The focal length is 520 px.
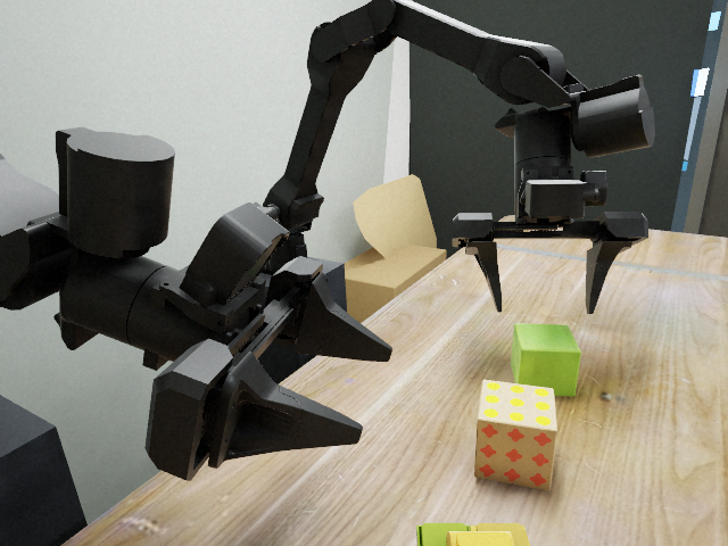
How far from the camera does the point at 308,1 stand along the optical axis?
5.512ft

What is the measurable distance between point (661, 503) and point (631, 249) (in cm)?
59.7

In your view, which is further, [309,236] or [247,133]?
[309,236]

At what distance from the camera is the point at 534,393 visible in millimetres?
417

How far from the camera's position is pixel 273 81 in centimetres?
160.1

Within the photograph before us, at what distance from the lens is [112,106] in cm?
117.6

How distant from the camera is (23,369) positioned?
3.615ft

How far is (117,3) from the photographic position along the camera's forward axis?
3.774 ft

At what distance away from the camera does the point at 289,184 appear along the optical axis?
77.2 centimetres

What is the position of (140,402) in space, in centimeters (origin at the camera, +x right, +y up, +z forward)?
(-59.4, -34.3, 136.9)

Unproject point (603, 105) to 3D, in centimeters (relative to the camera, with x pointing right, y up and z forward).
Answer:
(22.6, 15.8, 48.7)

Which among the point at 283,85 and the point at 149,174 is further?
the point at 283,85

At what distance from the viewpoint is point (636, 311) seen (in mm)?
668

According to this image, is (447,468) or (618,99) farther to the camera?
(618,99)

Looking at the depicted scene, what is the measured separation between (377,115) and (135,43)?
111.5 centimetres

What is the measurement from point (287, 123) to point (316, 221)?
378 millimetres

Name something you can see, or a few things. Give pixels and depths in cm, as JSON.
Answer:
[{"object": "green block", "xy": [559, 355], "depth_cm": 48.7}, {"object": "patterned cube", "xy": [503, 441], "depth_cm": 39.0}]

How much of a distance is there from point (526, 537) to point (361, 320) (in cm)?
168.5
